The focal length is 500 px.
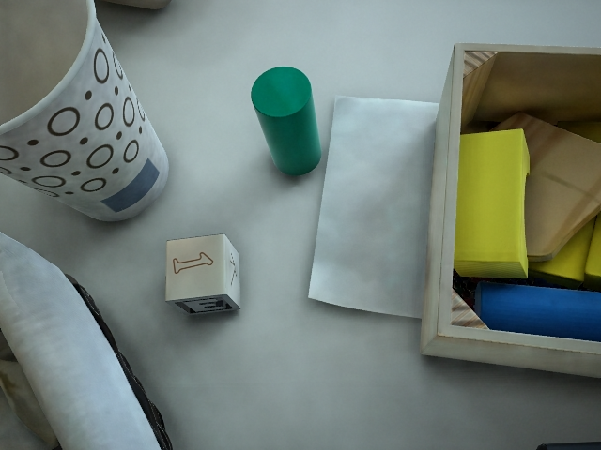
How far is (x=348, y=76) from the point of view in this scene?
30.3cm

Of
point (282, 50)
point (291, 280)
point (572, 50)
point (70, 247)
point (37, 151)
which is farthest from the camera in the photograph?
point (282, 50)

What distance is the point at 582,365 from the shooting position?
199 mm

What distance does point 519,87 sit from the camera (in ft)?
0.792

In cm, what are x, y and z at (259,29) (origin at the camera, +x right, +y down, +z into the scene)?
(-2.6, -12.7, 32.4)

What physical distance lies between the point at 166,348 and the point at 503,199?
6.98 inches

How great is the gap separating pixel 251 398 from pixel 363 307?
0.070 metres

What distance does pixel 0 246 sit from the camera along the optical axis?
7.49 inches

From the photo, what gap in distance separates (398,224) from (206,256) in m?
0.101

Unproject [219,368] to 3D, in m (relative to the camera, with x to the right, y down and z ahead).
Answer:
(-0.041, 0.072, 0.250)

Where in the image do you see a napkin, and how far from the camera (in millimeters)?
(364, 274), 253 millimeters

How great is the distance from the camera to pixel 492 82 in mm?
240

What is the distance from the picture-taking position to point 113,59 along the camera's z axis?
214 millimetres

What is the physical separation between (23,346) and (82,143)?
84 mm

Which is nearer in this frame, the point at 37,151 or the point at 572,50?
the point at 37,151

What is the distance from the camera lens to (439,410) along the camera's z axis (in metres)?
0.231

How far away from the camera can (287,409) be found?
0.784ft

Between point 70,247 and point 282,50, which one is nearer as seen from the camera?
point 70,247

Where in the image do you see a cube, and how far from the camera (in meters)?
[202,276], 0.235 meters
